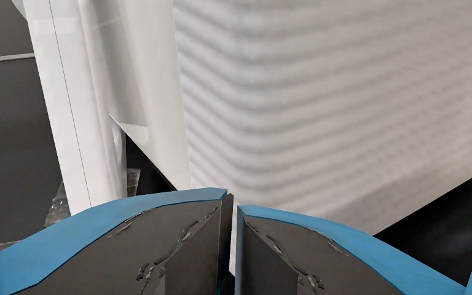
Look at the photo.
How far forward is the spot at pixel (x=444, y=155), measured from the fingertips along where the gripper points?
9.8 cm
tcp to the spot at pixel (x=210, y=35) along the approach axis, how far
3.9 cm
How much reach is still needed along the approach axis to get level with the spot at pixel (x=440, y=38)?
6.4 cm
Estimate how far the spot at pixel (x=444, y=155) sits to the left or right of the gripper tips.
right 8.9 cm
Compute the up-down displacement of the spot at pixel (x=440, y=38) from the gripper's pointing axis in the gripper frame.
up 4.5 cm
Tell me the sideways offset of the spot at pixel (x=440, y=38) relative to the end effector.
right 6.8 cm
